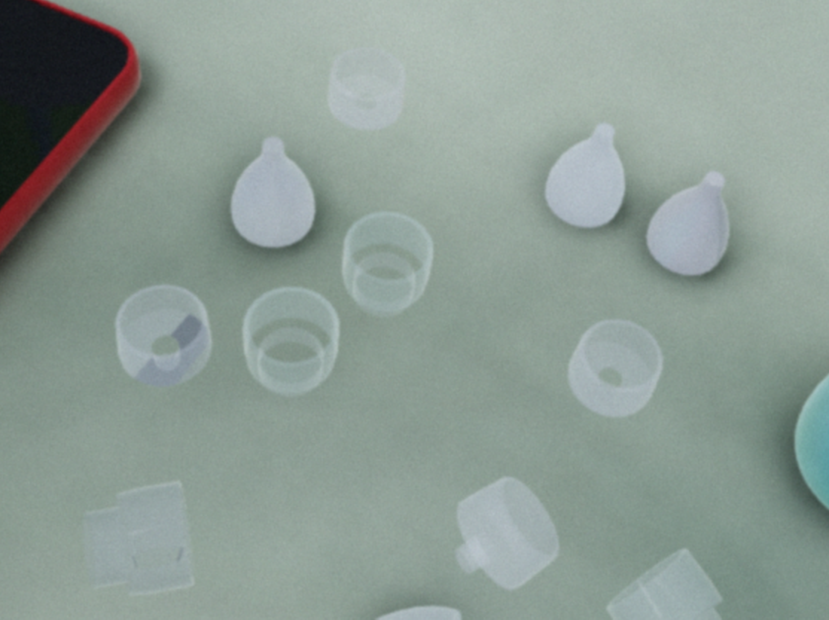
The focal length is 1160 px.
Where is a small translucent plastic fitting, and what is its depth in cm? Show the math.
Position in the image: (637, 353)
Endpoints: (596, 411), (634, 324)
Apparent size = sqrt((634 - 596)**2 + (411 - 324)**2) = 95 px
True size ~ 2.2 cm
Distance = focal length * true size / apparent size = 1160 * 2.2 / 95 = 26.9 cm
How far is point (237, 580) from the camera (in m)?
0.230
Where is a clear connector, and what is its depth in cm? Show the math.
Position in the image: (122, 547)
Endpoints: (128, 490), (145, 594)
Apparent size = sqrt((145 - 128)**2 + (594 - 490)**2) = 105 px
True size ~ 1.9 cm
Distance = focal length * true size / apparent size = 1160 * 1.9 / 105 = 21.0 cm
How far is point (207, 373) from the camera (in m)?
0.255
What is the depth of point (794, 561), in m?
0.249
